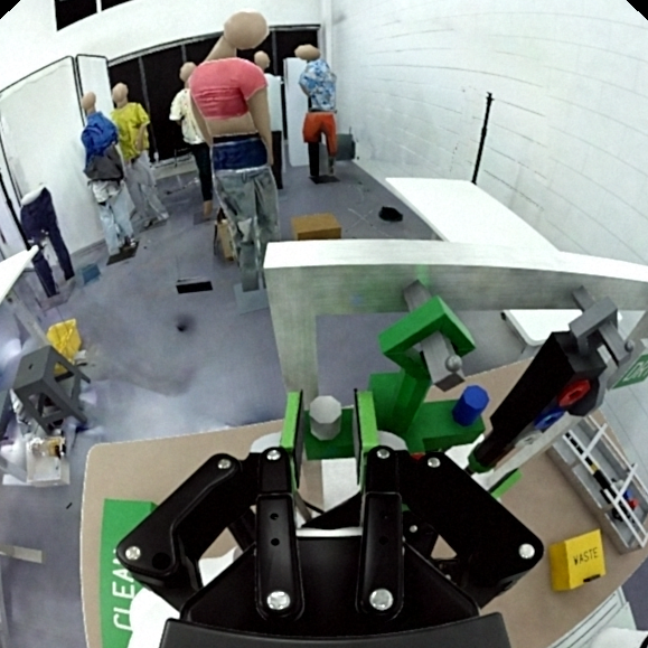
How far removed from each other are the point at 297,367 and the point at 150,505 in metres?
0.436

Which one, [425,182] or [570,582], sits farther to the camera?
[425,182]

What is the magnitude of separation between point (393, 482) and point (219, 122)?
5.741ft

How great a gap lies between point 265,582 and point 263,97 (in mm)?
1799

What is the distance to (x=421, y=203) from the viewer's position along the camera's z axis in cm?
145.8

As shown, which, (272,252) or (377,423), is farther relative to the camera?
(377,423)

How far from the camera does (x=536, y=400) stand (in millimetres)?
159

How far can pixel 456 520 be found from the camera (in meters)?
0.086

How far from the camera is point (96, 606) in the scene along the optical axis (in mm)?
282

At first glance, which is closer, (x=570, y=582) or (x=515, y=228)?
(x=570, y=582)

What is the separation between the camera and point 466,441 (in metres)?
0.172

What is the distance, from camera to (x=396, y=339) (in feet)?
0.376

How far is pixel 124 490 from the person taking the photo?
18.07 inches

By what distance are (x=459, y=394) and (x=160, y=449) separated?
63.1 cm

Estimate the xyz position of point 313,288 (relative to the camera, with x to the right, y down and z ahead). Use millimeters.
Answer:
(-4, -15, 132)

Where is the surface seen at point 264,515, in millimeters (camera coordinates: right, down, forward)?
(-18, 56, 79)

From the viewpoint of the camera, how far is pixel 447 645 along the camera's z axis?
23 mm
